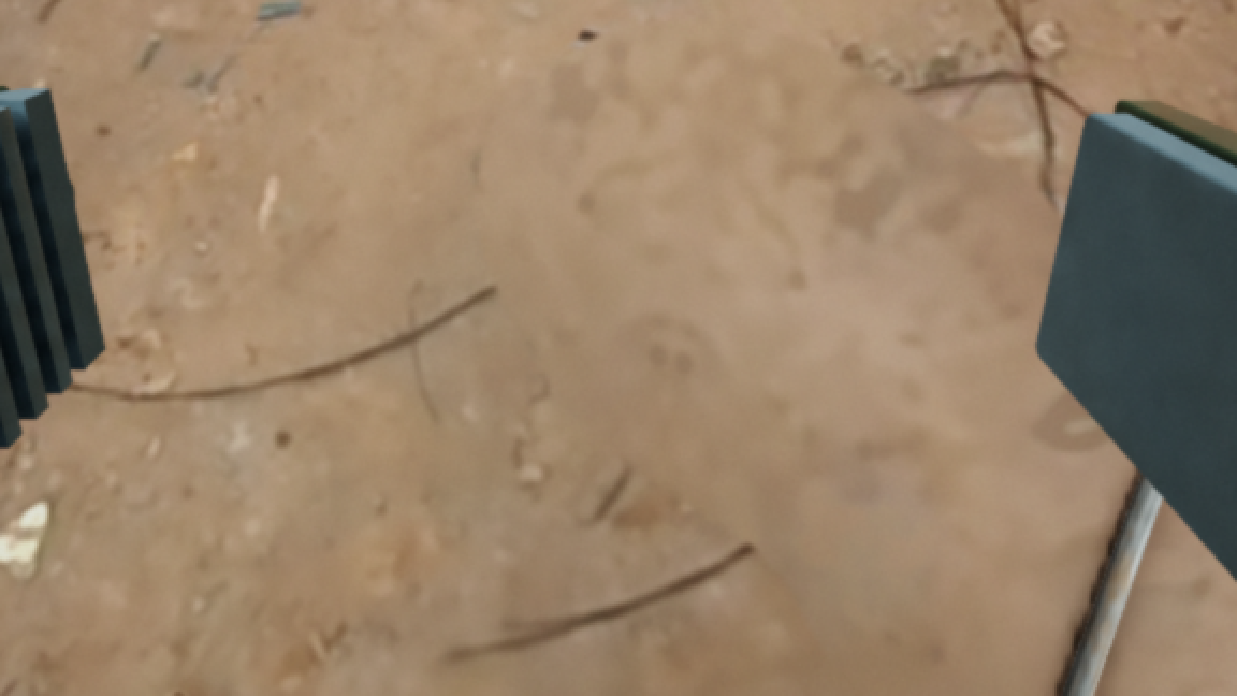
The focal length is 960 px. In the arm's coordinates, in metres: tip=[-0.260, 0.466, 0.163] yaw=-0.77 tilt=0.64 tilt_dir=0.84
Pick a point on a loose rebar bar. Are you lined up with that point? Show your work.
Loose rebar bar: pixel (1113, 593)
Spot straight below the gripper: (600, 427)
Error right in the picture ≈ 0.163 m
Error up in the picture ≈ -0.051 m
Picture right, in the arm's axes = (cos(yaw), sin(yaw)) = (cos(-0.77), sin(-0.77)) = (0.718, -0.696)
Picture up, in the arm's axes = (-sin(yaw), cos(yaw)) = (0.696, 0.718)
Move = error right · picture right + error up · picture up = 0.163 · (0.718, -0.696) + (-0.051) · (0.696, 0.718) = (0.082, -0.150) m
Target = tip + move = (-0.260, 0.466) + (0.082, -0.150) = (-0.178, 0.316) m
Distance to move = √(0.082² + (-0.150)²) = 0.171 m
Lined up (within 0.02 m)? 0.171 ≥ 0.02, so no
